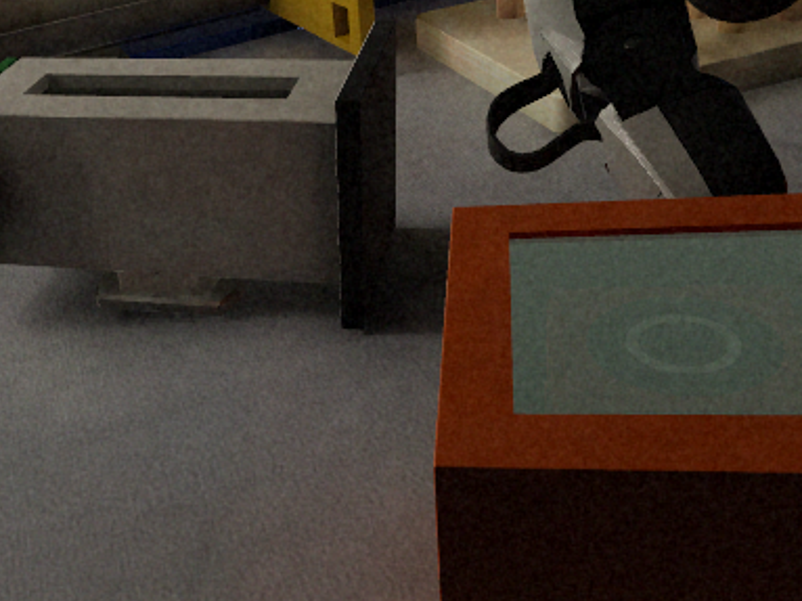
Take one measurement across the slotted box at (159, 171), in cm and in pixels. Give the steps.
Real span ≈ 6.0 cm
Endpoints: (159, 59), (159, 312)
Apparent span = 312 - 59 = 253 px
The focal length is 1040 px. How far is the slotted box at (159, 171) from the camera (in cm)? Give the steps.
Depth = focal length * real span / apparent span = 1040 * 6.0 / 253 = 24.7 cm
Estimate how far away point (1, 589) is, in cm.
17.6
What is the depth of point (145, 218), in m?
0.234
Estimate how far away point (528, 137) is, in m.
0.305
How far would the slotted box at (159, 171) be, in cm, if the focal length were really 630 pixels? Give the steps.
Depth = focal length * real span / apparent span = 630 * 6.0 / 253 = 14.9 cm
